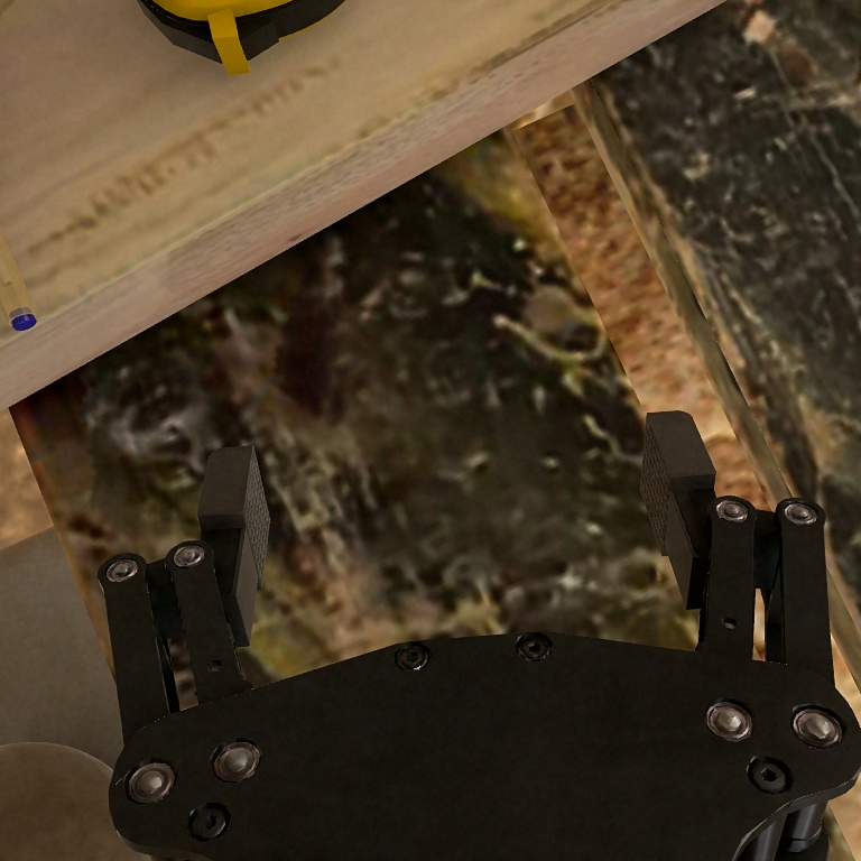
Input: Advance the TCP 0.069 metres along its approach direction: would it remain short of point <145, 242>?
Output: Yep.
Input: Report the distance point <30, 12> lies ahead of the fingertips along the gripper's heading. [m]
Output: 0.142
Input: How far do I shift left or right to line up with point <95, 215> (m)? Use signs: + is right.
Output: -0.085
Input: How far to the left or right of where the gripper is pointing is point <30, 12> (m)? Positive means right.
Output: -0.103
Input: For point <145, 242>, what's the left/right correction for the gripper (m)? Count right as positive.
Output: -0.073
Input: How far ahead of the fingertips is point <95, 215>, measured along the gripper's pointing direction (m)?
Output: 0.102
